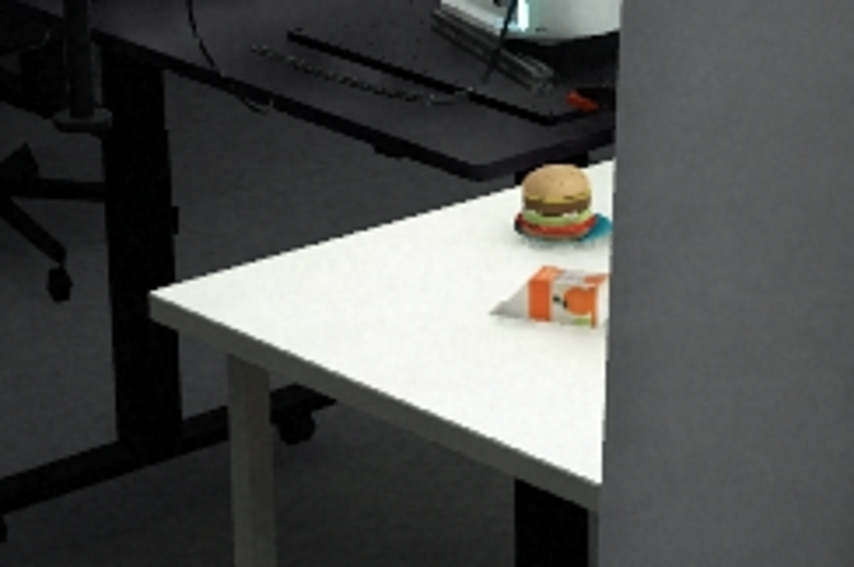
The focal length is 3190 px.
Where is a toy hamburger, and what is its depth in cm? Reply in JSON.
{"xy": [551, 197], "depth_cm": 315.2}
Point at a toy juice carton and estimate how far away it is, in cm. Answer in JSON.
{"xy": [579, 302], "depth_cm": 294.6}
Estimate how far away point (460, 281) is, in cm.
307.2
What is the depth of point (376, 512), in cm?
447.3
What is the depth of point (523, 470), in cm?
268.0
